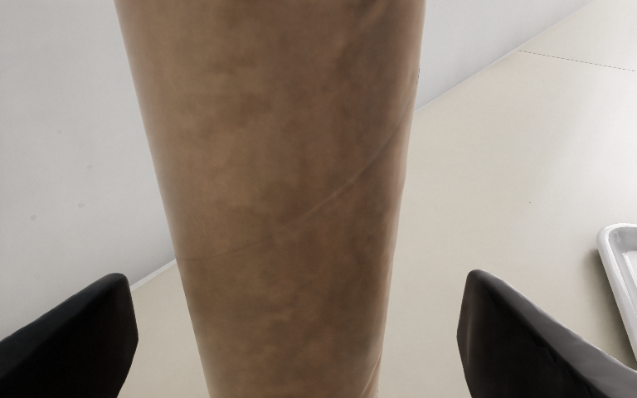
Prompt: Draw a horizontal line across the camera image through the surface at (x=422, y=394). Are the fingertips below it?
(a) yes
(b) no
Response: (b) no

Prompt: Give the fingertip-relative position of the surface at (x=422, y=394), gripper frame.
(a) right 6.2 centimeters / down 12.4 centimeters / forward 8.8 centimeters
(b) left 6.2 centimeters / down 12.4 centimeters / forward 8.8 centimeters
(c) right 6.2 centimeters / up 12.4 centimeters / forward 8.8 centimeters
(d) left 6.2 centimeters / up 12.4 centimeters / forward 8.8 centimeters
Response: (a) right 6.2 centimeters / down 12.4 centimeters / forward 8.8 centimeters

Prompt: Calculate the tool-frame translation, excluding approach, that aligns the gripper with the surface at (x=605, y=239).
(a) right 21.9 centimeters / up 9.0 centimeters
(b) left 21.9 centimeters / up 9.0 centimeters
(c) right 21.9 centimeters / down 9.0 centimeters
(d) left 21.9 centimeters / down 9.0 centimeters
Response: (c) right 21.9 centimeters / down 9.0 centimeters

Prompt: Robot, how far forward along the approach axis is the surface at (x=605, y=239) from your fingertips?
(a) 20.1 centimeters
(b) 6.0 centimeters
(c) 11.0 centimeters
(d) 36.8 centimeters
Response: (a) 20.1 centimeters

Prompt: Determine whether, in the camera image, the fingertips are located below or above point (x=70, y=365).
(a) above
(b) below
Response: (a) above

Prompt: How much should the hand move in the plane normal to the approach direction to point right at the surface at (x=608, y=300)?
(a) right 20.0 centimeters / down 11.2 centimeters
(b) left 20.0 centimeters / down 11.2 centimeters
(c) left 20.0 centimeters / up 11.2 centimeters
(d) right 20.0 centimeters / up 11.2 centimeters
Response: (a) right 20.0 centimeters / down 11.2 centimeters

